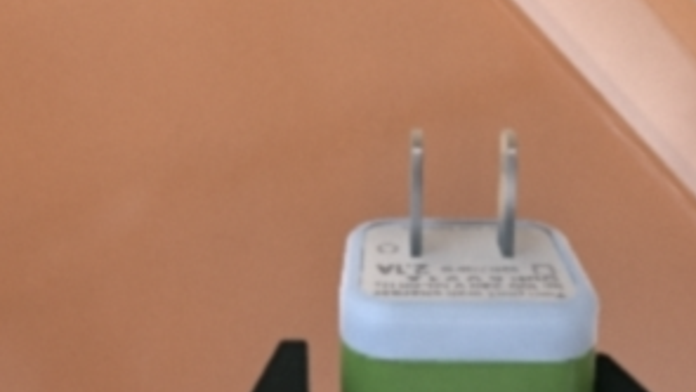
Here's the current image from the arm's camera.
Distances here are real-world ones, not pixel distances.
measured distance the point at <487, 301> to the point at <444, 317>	0.6 cm.
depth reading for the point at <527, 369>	10.0 cm.
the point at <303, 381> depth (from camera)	10.7 cm.
